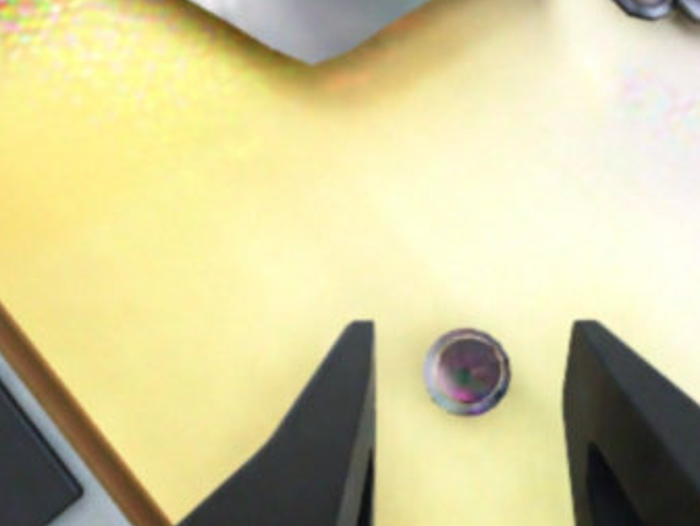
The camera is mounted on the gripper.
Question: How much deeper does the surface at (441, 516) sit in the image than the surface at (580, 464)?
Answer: about 0.028 m

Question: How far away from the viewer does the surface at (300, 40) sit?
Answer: about 0.136 m

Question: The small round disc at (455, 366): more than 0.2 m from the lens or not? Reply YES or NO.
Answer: NO

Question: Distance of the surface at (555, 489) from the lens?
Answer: about 0.130 m

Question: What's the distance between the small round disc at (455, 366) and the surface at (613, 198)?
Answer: about 0.038 m

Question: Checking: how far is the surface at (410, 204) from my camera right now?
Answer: about 0.139 m

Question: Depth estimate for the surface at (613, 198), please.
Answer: about 0.138 m

